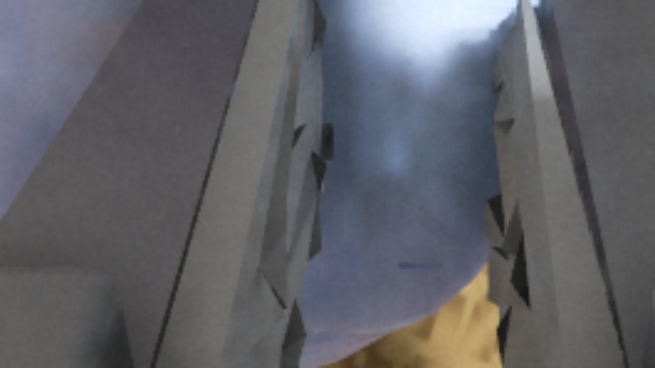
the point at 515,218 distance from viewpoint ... 46 millimetres.
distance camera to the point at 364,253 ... 65 millimetres.
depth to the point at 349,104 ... 62 millimetres.
